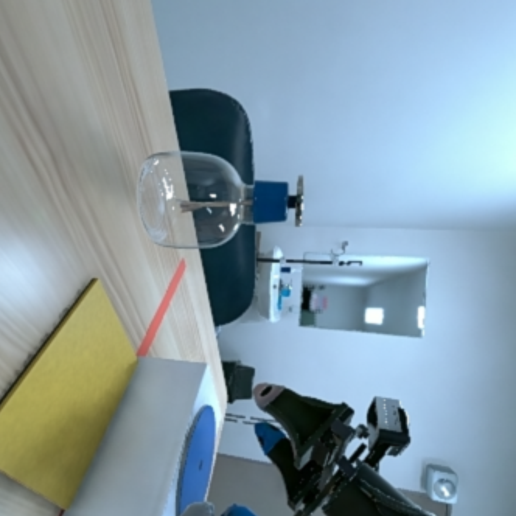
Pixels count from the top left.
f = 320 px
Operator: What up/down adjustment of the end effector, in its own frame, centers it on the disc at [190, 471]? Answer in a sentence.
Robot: The up/down move of the end effector in its own frame that lines it up with the disc at [190, 471] is 11.7 cm down.
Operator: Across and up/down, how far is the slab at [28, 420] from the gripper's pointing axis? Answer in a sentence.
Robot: The sideways and vertical offset from the gripper's axis to the slab at [28, 420] is 11.7 cm left and 2.6 cm down.
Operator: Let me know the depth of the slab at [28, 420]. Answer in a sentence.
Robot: From where the picture was taken, the slab at [28, 420] is about 19.6 cm away.
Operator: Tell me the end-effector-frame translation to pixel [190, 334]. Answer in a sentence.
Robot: The hand-frame displacement from the fingertips to pixel [190, 334] is 4.5 cm left, 8.3 cm down and 39.5 cm forward.
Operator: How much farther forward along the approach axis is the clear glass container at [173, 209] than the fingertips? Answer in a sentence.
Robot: The clear glass container at [173, 209] lies ahead of the gripper tips, along the gripper axis, by 21.4 cm.
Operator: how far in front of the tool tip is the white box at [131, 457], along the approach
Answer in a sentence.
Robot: Looking down the gripper's axis, the fingertips are behind the white box at [131, 457] by 13.8 cm.
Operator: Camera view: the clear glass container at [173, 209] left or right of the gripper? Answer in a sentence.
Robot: To reach the clear glass container at [173, 209], the hand has to go left.
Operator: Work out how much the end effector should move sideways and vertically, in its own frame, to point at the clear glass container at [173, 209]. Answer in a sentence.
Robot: The in-plane displacement from the gripper axis to the clear glass container at [173, 209] amounts to 4.2 cm left and 10.4 cm up.
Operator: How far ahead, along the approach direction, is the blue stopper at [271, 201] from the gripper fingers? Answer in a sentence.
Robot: The gripper's remaining advance to be level with the blue stopper at [271, 201] is 22.0 cm.
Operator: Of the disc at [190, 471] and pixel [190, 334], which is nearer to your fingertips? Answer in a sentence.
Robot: Out of the disc at [190, 471] and pixel [190, 334], the TCP is closer to the disc at [190, 471].
